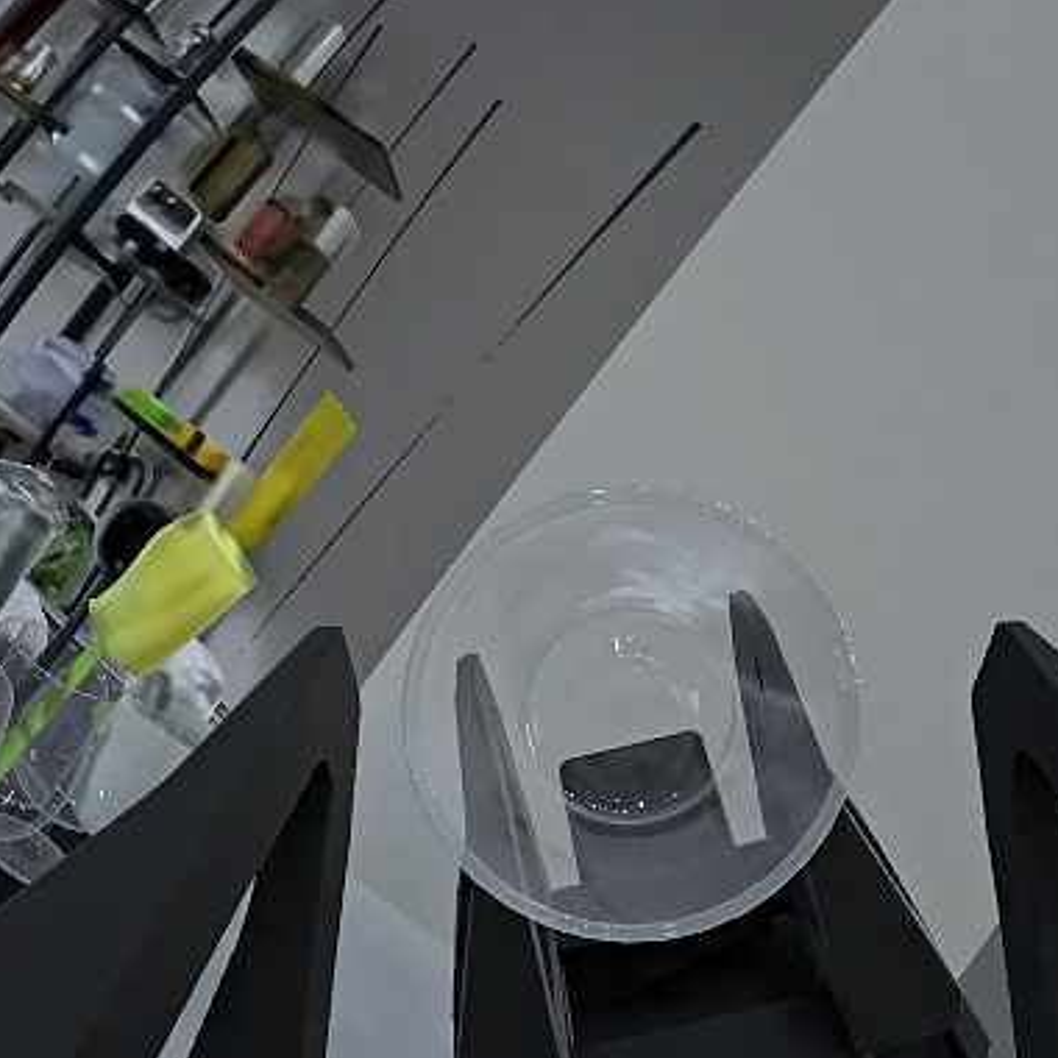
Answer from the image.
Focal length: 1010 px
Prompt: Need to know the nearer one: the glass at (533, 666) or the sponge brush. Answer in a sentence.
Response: Of the sponge brush and the glass at (533, 666), the one nearer the lens is the glass.

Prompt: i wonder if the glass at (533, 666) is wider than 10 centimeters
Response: No

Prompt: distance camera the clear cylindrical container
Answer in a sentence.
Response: In this image, the depth of the clear cylindrical container is roughly 57.8 centimeters.

